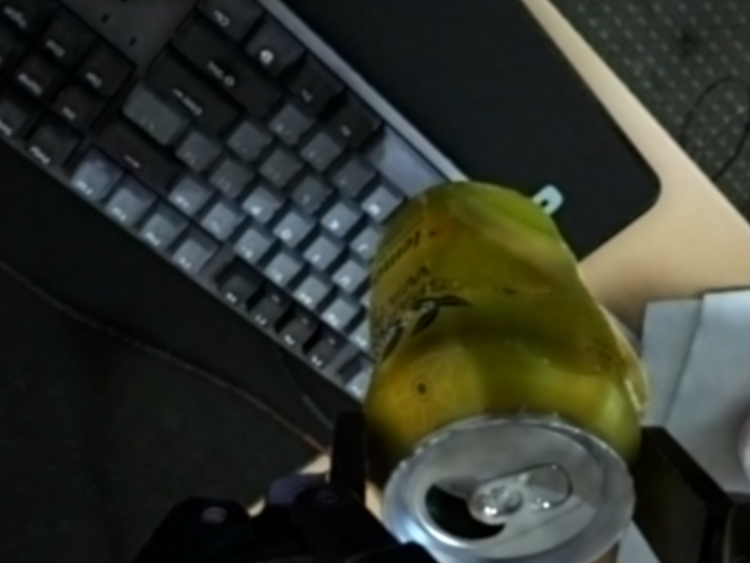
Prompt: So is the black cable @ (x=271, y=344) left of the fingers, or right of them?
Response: left

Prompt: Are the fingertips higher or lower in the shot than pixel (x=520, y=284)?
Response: lower

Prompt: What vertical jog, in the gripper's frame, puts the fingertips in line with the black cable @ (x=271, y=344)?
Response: down: 5.0 centimeters

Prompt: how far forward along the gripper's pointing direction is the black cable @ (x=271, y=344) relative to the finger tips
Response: around 22.5 centimeters

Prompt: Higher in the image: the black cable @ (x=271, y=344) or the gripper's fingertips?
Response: the black cable @ (x=271, y=344)

